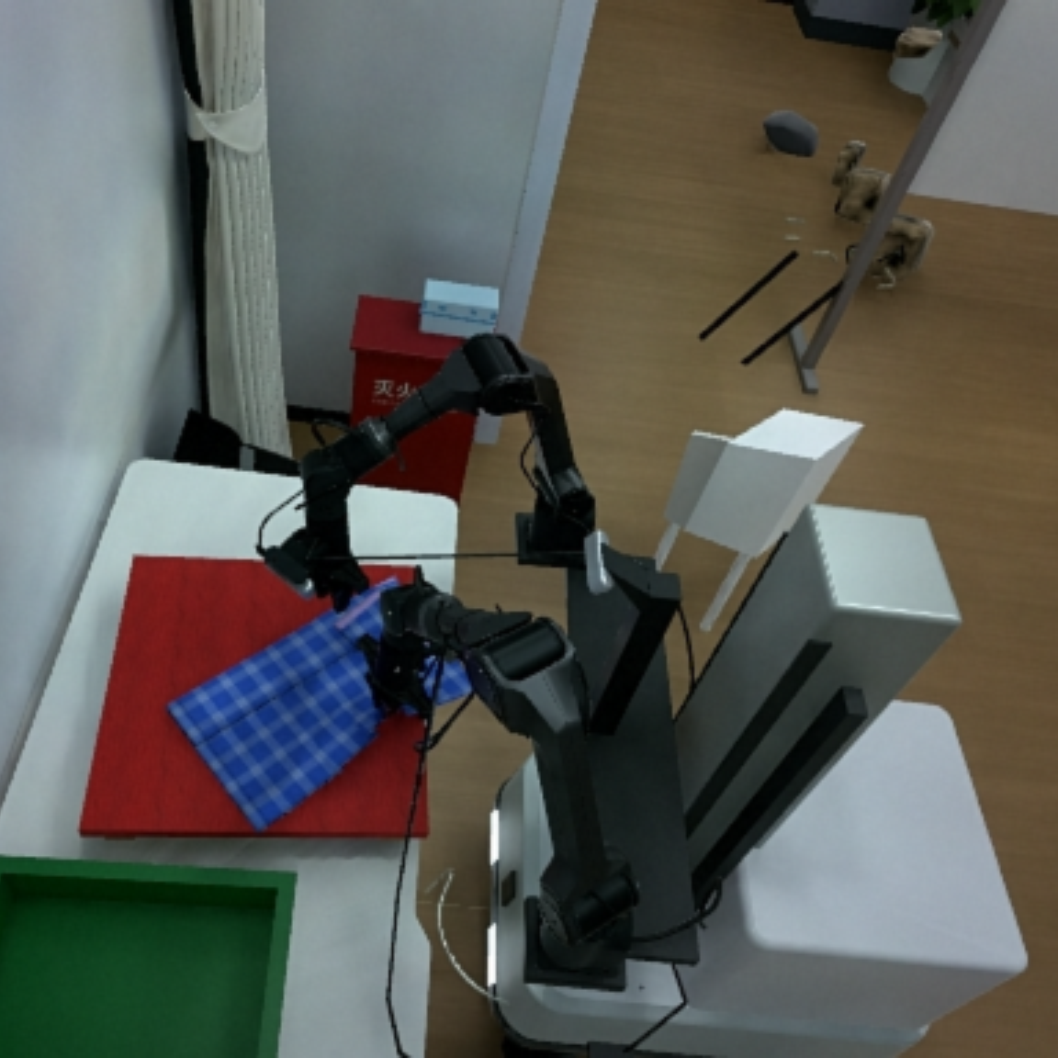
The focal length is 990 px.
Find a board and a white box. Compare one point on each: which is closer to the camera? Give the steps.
Board: at (141, 767), depth ≈ 133.4 cm
White box: at (464, 304), depth ≈ 233.4 cm
Compare the depths: 133.4 < 233.4
Closer: board
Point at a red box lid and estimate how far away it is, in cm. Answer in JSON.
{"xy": [373, 326], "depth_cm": 239.5}
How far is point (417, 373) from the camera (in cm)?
241.3
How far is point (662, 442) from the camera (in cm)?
311.2
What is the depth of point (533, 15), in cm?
207.2
